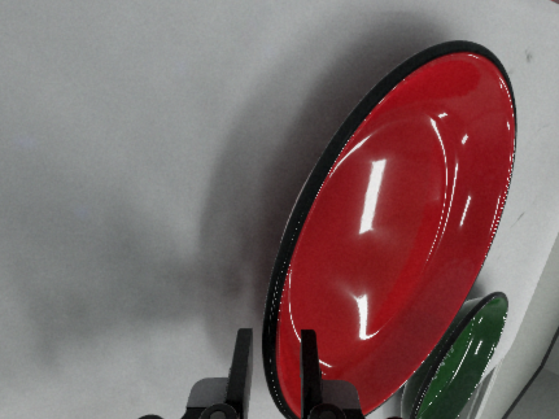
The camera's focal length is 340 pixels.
How far ahead of the fingertips is the red plate at (415, 260), measured along the gripper's pointing direction?
(A) 13 centimetres (B) 9 centimetres
Answer:
A
how far is the hand from pixel (397, 46) at the finger tips
(A) 26 centimetres (B) 41 centimetres (C) 17 centimetres (D) 65 centimetres
Answer:
C
camera view, up or down, to get the fingers pointed at pixel (353, 356)
(A) up (B) down
Answer:
B
Should the gripper go up or down in the onboard camera view so it's aimed squarely at pixel (154, 0)?
(A) down (B) up
Answer:
B
From the wrist camera, does the red plate at (415, 260) show up left or right of the gripper?
(A) right (B) left
Answer:
A
